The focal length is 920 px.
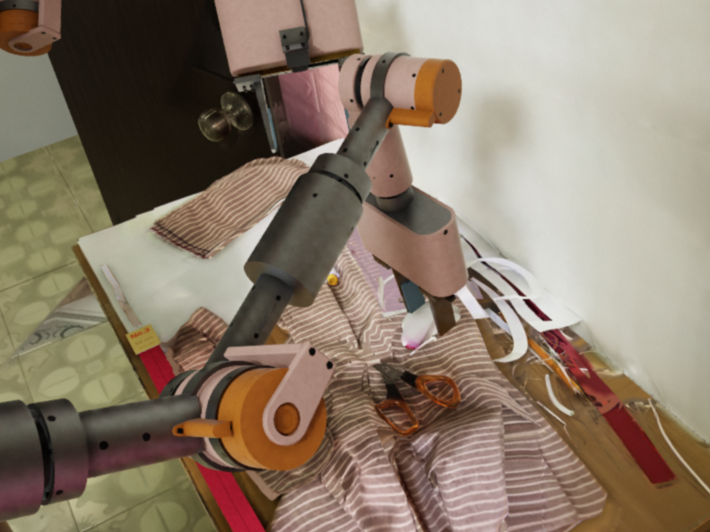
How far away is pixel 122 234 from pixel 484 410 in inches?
24.67

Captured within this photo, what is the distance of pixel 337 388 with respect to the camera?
0.984m

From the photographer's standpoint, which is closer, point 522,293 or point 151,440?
point 151,440

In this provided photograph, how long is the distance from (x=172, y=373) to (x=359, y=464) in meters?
0.289

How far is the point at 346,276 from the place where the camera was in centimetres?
112.9

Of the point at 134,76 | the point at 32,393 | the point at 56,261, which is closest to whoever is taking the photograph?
the point at 134,76

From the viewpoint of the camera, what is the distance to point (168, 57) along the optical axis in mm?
1601

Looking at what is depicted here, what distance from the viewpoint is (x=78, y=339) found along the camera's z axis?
2.318 metres

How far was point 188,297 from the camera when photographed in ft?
3.809

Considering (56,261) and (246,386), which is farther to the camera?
(56,261)

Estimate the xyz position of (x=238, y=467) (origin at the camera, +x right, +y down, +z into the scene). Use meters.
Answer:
(-0.074, 0.129, 0.586)

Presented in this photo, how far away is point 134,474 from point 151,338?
37.10 inches

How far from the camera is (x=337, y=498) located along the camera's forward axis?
877 mm

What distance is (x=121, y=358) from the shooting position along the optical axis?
7.351 feet

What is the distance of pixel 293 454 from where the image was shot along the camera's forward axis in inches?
22.26

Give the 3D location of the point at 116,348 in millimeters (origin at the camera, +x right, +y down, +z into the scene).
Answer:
(-585, 203, 2272)

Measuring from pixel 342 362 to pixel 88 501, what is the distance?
3.675 feet
